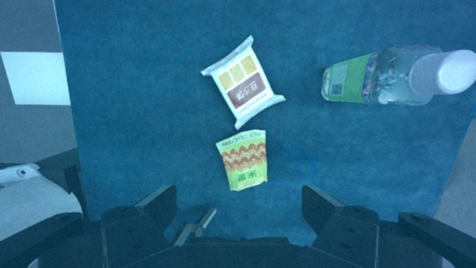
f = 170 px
fingertips—the clear drink bottle at [350, 79] distance, in cm? Tell me briefly.
Something like 20.1 cm.
Horizontal and vertical move so the jaws point at the yellow green snack packet at [233, 152], in cm? Tell me briefly.
Move 0.8 cm to the left and 1.3 cm up.
How much lateral travel brings the tool tip in line with the white snack packet at [248, 91], in cm? Tell me briefly.
1.5 cm to the right, more or less.
Please say distance from gripper finger tip until point [300, 75]. (Unit: cm) Tell me briefly.
I estimate 24.1 cm.
